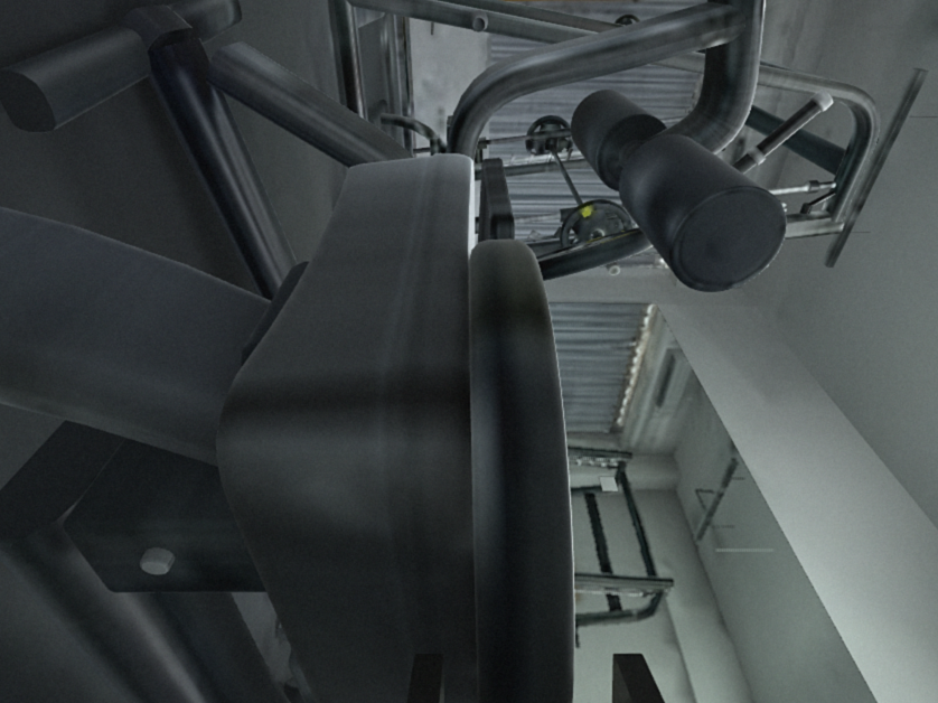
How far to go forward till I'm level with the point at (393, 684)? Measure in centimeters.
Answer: 7.1
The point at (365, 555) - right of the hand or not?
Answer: no
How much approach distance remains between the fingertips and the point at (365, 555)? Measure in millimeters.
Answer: 25
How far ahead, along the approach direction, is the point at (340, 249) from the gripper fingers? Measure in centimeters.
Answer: 11.9
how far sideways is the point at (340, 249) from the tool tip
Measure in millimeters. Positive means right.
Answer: -82
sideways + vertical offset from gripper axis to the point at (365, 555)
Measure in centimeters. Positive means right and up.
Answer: -5.1, 2.5
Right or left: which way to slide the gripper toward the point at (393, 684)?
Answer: left
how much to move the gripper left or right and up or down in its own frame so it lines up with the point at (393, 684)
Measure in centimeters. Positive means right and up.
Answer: -5.0, -5.5
